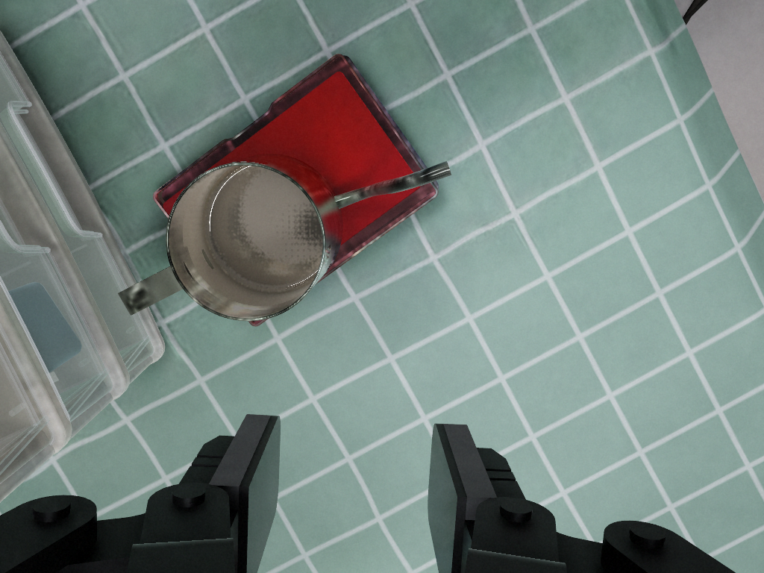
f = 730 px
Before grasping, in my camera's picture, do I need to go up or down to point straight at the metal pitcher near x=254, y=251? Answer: In the picture, up.
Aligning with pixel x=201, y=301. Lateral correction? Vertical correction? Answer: About 0.066 m left and 0.006 m up.
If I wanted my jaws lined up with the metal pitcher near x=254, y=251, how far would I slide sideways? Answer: Approximately 0.056 m left.
